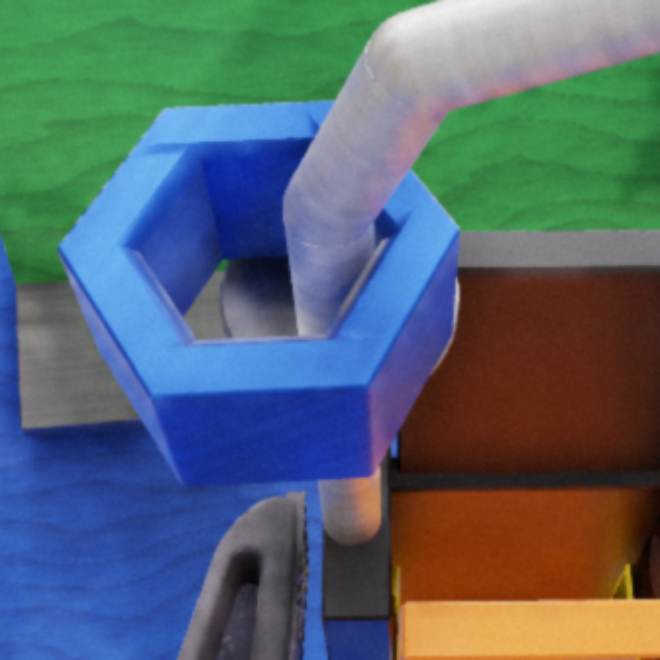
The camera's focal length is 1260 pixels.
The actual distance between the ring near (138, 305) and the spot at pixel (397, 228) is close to 15 millimetres.
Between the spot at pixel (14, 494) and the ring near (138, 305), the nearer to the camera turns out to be the ring near (138, 305).
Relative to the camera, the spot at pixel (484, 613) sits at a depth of 82 millimetres.
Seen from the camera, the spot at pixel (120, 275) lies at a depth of 71 millimetres.
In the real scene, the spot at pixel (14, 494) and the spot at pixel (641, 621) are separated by 187 millimetres, point to point.
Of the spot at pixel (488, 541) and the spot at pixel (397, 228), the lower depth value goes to the spot at pixel (397, 228).
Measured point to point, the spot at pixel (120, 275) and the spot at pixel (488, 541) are 63 millimetres apart.
